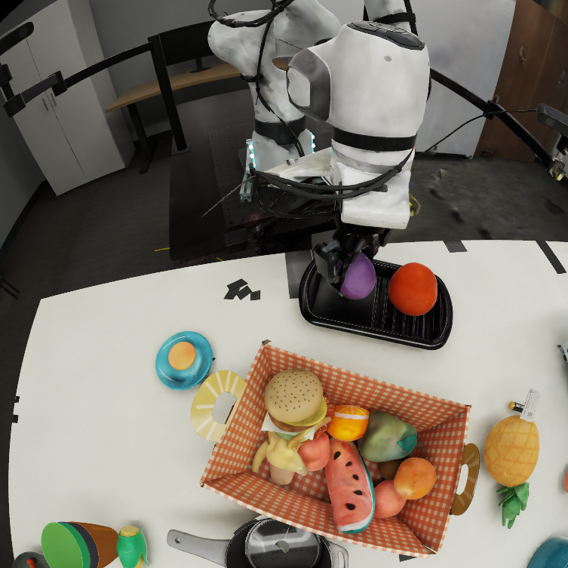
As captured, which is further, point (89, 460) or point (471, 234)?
point (471, 234)

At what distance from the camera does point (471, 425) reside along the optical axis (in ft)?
1.078

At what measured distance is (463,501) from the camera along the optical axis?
7.21 inches

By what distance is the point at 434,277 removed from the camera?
1.312 feet

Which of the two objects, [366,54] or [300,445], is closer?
[366,54]

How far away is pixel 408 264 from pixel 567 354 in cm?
36.9

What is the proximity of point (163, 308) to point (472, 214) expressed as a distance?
2119mm

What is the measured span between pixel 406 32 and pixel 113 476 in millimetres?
641

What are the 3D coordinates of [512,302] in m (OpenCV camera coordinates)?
(0.457, 0.022, 0.452)

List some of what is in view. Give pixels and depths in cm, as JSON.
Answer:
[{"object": "toy hamburger", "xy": [293, 401], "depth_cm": 28.1}, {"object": "pineapple toy", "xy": [520, 450], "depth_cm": 23.1}, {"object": "pear plush toy", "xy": [387, 428], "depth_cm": 28.0}, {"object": "brown cup", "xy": [106, 541], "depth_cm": 21.5}]

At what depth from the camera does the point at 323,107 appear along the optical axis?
251 millimetres

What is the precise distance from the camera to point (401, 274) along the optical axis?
1.340 ft

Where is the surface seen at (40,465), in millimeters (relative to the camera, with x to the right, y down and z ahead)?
(-447, 303, 311)

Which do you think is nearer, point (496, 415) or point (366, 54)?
point (366, 54)

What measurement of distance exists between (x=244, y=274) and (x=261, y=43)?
436mm

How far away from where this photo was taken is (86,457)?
12.96 inches

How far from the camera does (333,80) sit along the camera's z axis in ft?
0.727

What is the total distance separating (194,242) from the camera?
610 mm
